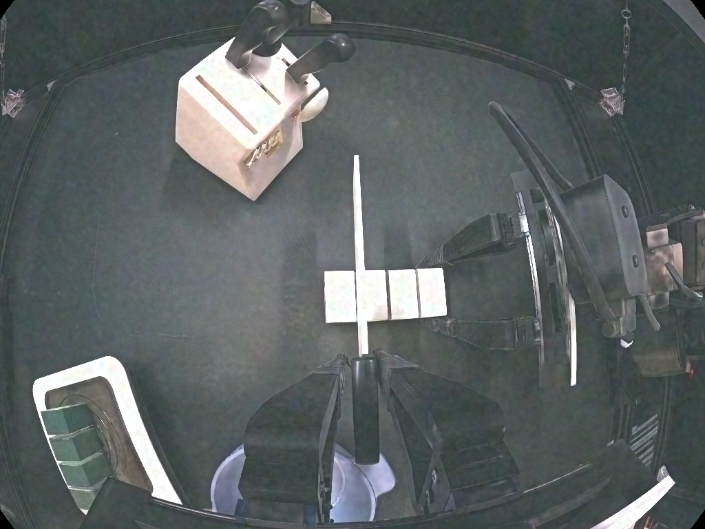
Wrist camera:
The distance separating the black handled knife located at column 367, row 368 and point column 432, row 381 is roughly 0.037 m.
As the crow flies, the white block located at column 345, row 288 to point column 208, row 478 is 0.217 m.
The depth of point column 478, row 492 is 0.050 m.
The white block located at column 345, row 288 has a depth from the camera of 0.211 m.
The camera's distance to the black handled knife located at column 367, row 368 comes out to 0.125 m.
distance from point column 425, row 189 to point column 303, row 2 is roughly 0.207 m
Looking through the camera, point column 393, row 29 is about 0.318 m away.
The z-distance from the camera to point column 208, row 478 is 0.197 m.
